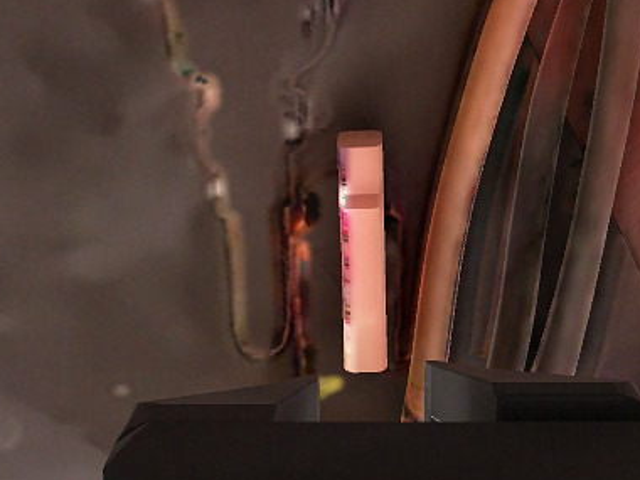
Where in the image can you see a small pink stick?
(368, 295)

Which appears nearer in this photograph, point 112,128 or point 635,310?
point 112,128

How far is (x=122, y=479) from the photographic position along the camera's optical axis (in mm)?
120

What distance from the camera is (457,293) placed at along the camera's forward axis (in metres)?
0.266

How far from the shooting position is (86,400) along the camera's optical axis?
286 millimetres

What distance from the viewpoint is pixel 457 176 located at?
239 mm

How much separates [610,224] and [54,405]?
156 mm

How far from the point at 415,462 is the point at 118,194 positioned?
15.0cm

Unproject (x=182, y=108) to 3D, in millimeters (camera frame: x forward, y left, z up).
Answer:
(242, 32, 31)

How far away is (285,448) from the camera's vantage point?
12.4 centimetres

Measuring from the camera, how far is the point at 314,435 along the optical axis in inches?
4.95

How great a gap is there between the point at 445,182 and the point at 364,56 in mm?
35

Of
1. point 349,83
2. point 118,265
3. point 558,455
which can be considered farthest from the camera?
point 118,265

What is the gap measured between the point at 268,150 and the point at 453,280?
0.055m

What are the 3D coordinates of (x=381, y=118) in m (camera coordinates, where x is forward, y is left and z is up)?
(0.242, -0.014, 0.028)

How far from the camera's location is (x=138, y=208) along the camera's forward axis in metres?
0.256

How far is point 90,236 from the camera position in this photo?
260 millimetres

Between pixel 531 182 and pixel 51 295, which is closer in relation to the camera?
pixel 531 182

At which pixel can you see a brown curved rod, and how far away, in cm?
[435,310], 25.7 cm
